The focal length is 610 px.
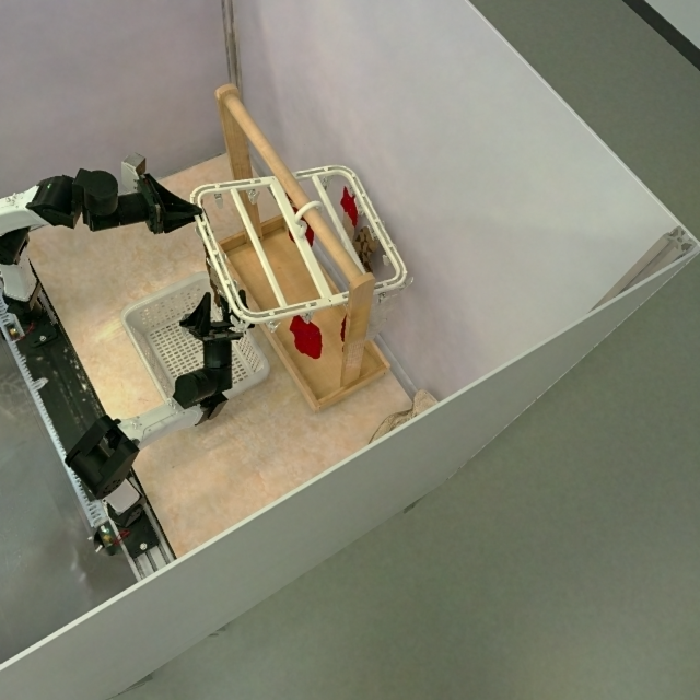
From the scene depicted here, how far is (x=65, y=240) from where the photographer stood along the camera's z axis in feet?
5.673

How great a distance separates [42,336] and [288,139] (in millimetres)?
826

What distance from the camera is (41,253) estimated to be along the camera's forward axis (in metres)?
1.704

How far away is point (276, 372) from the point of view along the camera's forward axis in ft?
5.334

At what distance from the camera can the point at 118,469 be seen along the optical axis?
1061mm

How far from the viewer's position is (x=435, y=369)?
4.926 feet

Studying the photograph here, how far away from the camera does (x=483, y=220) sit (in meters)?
1.042

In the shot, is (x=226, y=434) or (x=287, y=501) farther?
(x=226, y=434)

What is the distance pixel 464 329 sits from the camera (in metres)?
1.282

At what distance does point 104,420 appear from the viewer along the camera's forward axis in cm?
107.4

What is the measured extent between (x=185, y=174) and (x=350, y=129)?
756 millimetres

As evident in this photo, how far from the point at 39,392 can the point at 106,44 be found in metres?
0.867

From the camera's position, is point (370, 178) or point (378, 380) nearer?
point (370, 178)

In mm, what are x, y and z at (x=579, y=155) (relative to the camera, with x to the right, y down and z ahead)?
(299, -254, 795)

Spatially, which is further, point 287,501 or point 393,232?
point 393,232

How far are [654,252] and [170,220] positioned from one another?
0.867 m

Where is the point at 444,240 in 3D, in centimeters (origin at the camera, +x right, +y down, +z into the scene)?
(18.4, -21.4, 118.3)
